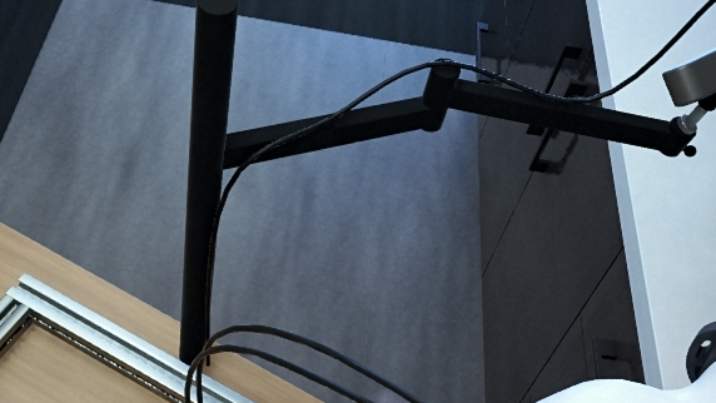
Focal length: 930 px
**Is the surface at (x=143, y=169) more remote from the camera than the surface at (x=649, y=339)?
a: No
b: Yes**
b

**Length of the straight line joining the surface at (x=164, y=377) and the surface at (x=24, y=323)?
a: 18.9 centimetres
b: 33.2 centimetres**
a

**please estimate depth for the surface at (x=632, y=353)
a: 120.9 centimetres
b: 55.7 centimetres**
a

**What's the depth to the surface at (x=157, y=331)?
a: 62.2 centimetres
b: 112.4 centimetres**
b

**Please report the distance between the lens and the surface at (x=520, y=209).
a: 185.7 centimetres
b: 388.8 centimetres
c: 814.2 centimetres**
a

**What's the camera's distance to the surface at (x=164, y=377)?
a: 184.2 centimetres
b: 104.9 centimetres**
b

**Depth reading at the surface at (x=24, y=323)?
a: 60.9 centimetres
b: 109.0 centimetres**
b

